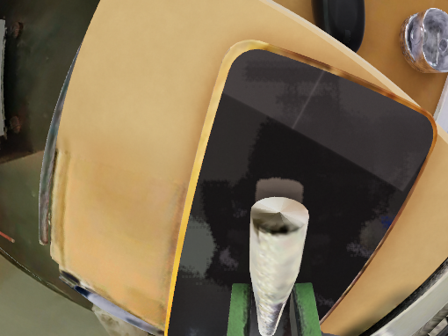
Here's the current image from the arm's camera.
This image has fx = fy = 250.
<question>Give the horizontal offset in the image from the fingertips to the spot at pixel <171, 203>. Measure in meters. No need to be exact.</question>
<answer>Probably 0.04 m to the left.</answer>
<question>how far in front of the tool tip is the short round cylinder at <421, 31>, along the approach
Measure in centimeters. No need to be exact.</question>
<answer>17 cm forward.</answer>
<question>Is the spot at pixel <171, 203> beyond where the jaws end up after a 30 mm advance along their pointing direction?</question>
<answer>no</answer>
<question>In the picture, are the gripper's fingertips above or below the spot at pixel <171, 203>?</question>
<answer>In the picture, the gripper's fingertips are below the spot at pixel <171, 203>.</answer>
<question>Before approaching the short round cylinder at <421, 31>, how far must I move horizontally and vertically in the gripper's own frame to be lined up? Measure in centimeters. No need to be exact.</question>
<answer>Go 18 cm to the right and 16 cm up.</answer>
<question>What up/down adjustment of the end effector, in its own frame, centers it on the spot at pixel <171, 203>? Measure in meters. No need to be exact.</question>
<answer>For the arm to point straight at the spot at pixel <171, 203>, its up/down shift in gripper coordinates is 0.04 m up.</answer>
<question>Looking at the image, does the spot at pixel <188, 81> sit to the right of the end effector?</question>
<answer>no</answer>
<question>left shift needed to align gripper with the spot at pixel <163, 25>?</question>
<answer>yes</answer>
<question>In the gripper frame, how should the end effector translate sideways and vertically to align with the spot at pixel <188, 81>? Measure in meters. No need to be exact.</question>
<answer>The alignment correction needed for the spot at pixel <188, 81> in the tool frame is 0.03 m to the left and 0.09 m up.</answer>
